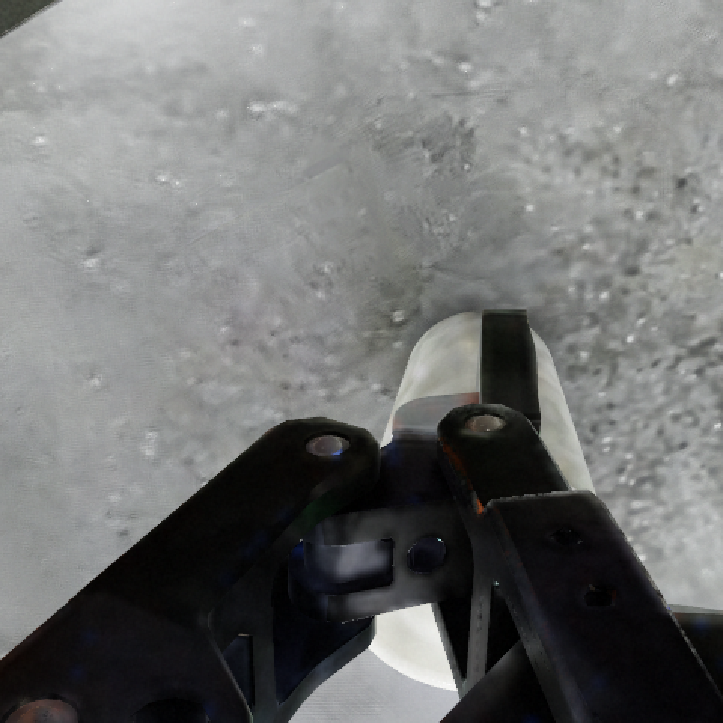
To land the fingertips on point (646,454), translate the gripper 57 millimetres right, 168 millimetres down and 261 millimetres forward.
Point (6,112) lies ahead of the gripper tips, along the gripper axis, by 264 millimetres.
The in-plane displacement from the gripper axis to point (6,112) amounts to 212 millimetres left and 15 millimetres down.
